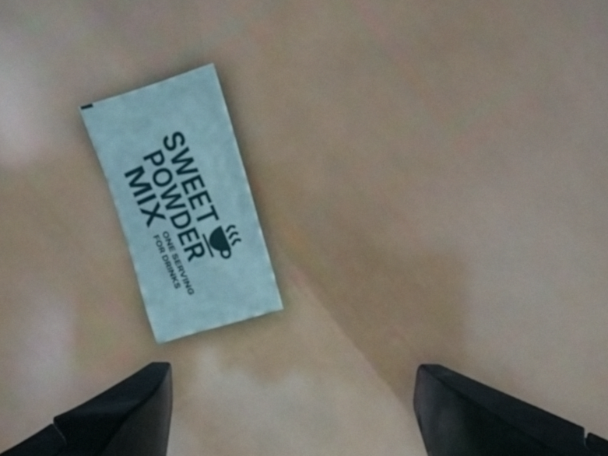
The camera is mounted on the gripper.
The span of the sweetener packet at (x=171, y=219) from edge to edge is 3.3 centimetres.
A ruler laid along the sweetener packet at (x=171, y=219) would read about 6.0 centimetres.
Along the camera's viewing axis, the sweetener packet at (x=171, y=219) is 12.6 centimetres out.
